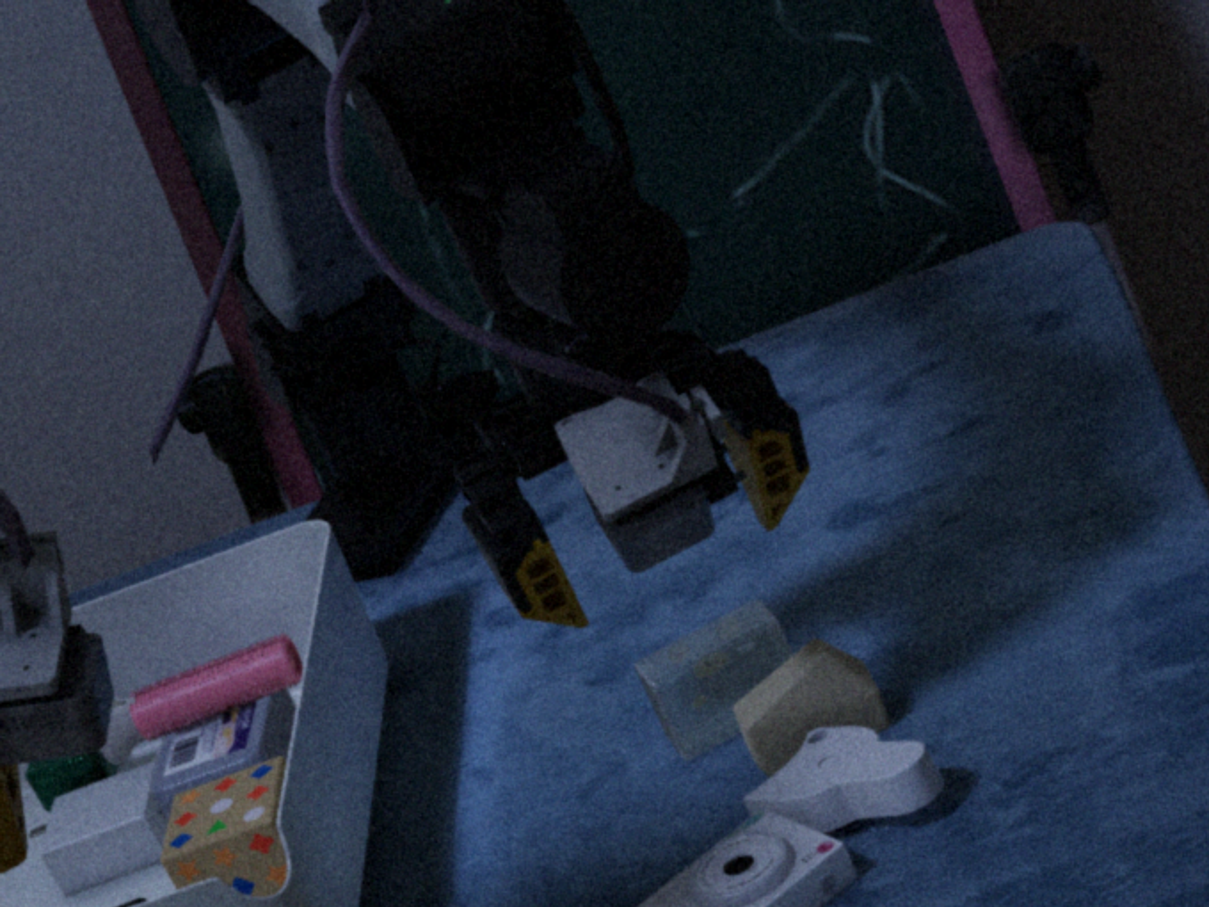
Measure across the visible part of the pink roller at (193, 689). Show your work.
Actual size ≈ 2.7 cm
Opposite edges: (185, 670), (206, 718)
Apparent size = √((206 − 185)² + (718 − 670)²) = 52 px
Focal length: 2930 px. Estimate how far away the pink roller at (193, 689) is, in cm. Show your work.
Distance from the camera = focal length × actual size / apparent size = 2930 × 2.7 / 52 = 152.1 cm
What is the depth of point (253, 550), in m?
1.49
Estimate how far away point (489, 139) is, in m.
1.21
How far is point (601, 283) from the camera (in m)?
1.14
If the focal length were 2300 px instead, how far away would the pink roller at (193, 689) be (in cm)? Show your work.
Distance from the camera = focal length × actual size / apparent size = 2300 × 2.7 / 52 = 119.4 cm
